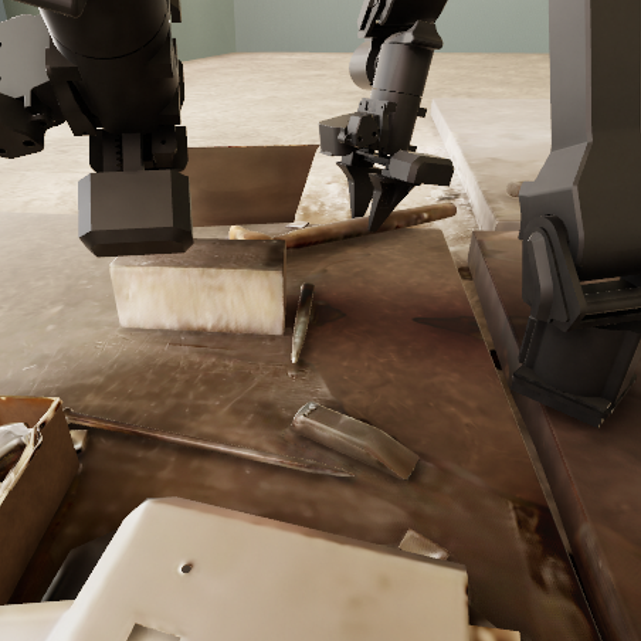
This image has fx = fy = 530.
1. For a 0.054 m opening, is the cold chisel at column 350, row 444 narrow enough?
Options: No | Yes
Yes
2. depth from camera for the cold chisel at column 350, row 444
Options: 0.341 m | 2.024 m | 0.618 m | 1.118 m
0.341 m
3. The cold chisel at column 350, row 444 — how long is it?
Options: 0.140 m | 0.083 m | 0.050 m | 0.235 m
0.083 m
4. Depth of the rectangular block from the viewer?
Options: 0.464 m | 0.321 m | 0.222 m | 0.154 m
0.464 m
